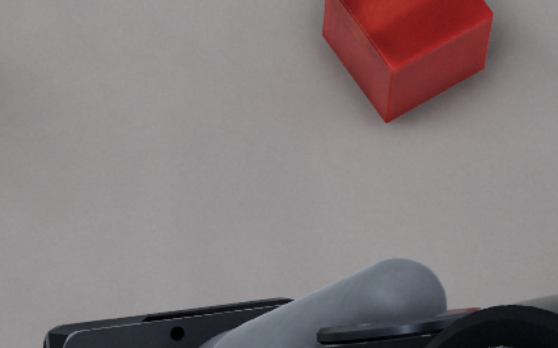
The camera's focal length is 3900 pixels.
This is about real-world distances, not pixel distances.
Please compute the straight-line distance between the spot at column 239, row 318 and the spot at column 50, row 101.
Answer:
0.25 meters.
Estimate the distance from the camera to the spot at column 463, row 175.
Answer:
1.27 meters.
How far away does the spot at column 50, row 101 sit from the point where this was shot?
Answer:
1.28 meters.
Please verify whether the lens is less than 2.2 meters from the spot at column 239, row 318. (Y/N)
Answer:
Y.
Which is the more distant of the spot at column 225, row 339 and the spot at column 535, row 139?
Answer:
The spot at column 535, row 139.
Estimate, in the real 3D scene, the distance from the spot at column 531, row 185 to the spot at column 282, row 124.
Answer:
0.08 meters.
